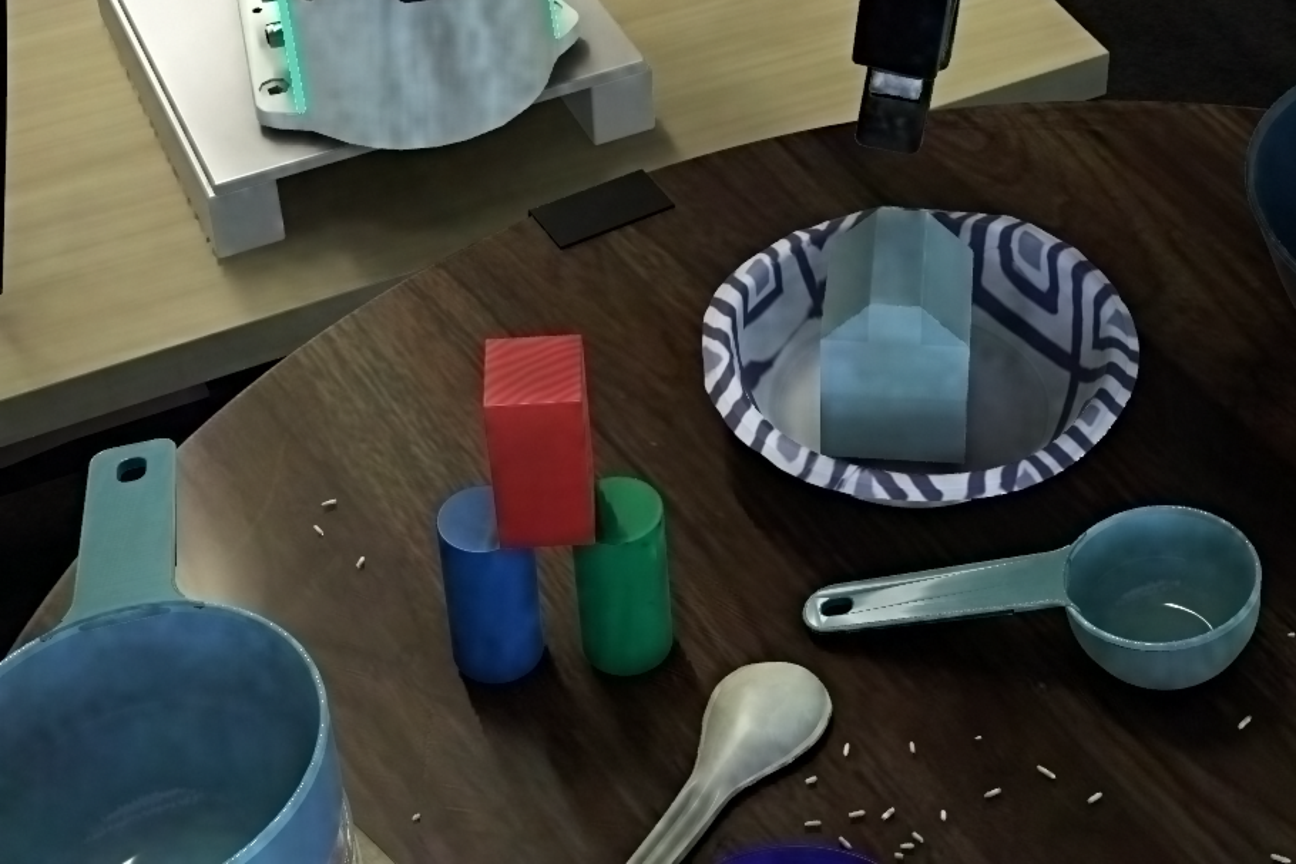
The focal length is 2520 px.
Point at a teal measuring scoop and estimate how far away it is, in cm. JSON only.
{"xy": [1174, 601], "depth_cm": 81.5}
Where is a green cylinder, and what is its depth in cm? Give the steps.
Pixel: (613, 572)
Endpoints: (575, 579), (667, 572)
Size in pixels = √((667 − 575)² + (579 − 572)²) = 92 px
Physical size ≈ 2.9 cm
Distance = focal length × physical size / size in pixels = 2520 × 2.9 / 92 = 79.4 cm
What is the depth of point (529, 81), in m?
1.363
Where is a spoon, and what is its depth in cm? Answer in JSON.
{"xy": [771, 713], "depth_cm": 77.3}
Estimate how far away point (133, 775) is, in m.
0.598
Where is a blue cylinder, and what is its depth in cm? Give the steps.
Pixel: (482, 575)
Endpoints: (444, 590), (538, 578)
Size in pixels = √((538 − 444)² + (590 − 578)²) = 95 px
Physical size ≈ 2.9 cm
Distance = focal length × physical size / size in pixels = 2520 × 2.9 / 95 = 76.9 cm
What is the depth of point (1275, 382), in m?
0.903
